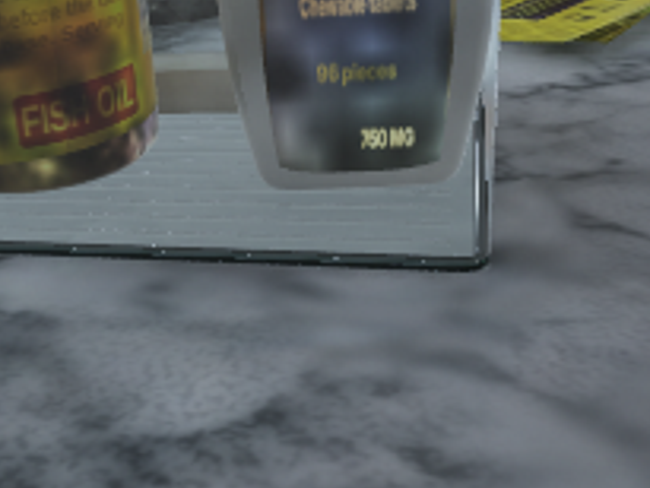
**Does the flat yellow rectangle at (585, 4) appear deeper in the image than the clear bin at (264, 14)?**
Yes

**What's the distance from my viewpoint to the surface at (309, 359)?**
0.205 m

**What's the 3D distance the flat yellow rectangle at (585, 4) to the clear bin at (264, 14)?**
0.297 m

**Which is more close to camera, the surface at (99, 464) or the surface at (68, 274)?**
The surface at (99, 464)

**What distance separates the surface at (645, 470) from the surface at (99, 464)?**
0.091 m

